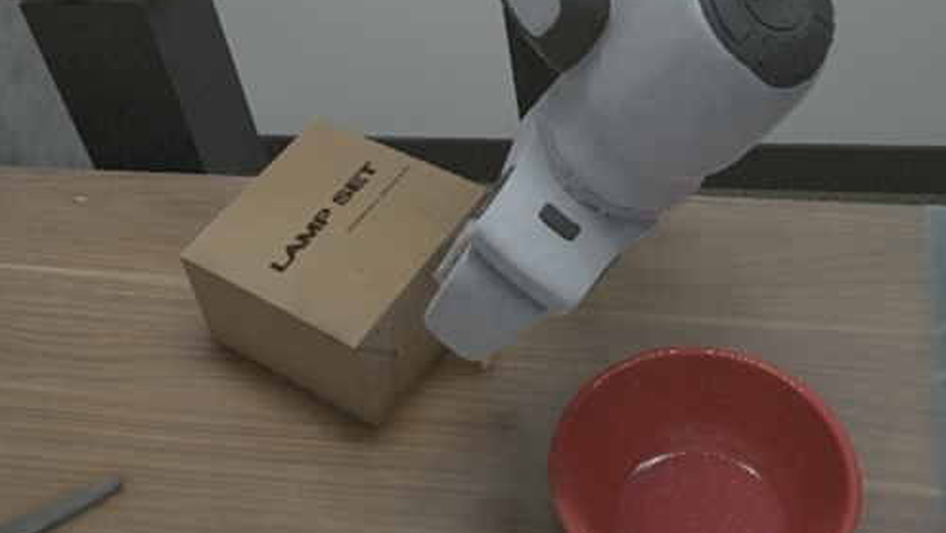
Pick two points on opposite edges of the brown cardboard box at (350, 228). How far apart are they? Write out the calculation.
Physical size ≈ 17.0 cm
Edge pixels: (273, 369), (394, 149)
Size in the image = √((394 − 273)² + (369 − 149)²) = 251 px
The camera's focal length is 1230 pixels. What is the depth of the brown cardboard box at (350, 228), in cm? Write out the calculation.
Distance from the camera = focal length × physical size ÷ size in the image = 1230 × 17.0 ÷ 251 = 83.3 cm
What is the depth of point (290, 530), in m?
0.751
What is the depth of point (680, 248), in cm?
85.1
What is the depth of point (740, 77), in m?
0.508
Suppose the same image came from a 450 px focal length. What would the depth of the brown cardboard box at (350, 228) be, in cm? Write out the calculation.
Distance from the camera = focal length × physical size ÷ size in the image = 450 × 17.0 ÷ 251 = 30.5 cm
